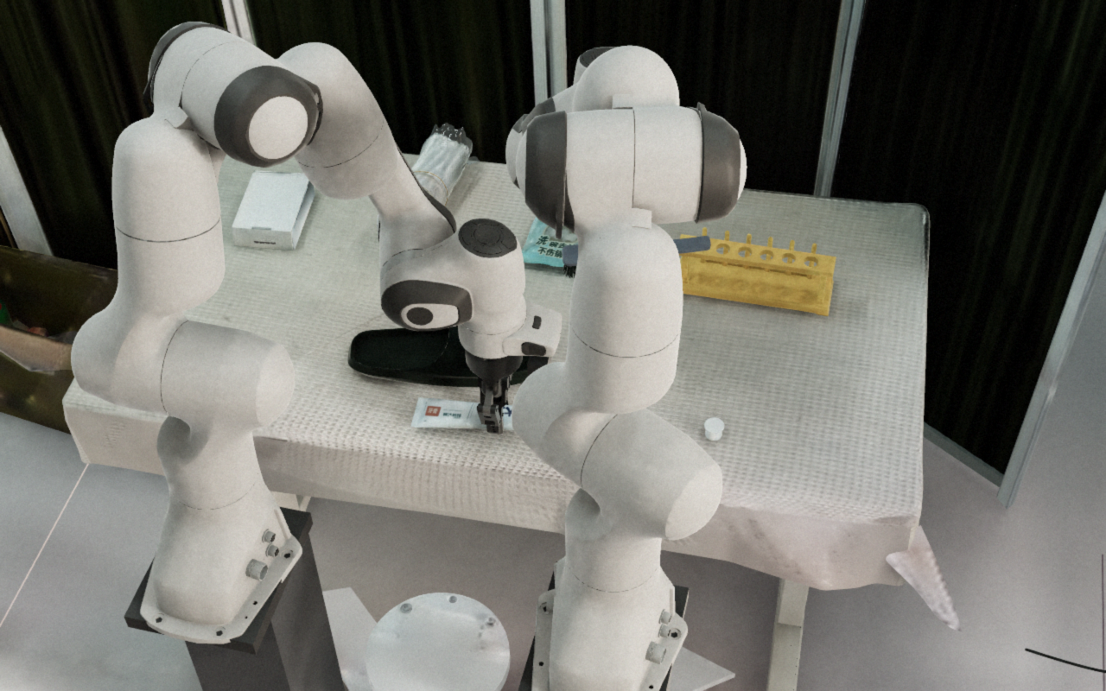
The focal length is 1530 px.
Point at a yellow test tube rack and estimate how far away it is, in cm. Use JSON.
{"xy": [777, 284], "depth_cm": 226.3}
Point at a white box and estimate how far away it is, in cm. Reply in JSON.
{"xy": [268, 195], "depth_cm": 237.7}
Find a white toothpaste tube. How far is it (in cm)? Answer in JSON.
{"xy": [429, 412], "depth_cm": 210.4}
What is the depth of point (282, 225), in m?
2.332
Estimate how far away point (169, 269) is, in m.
1.588
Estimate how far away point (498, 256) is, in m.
1.822
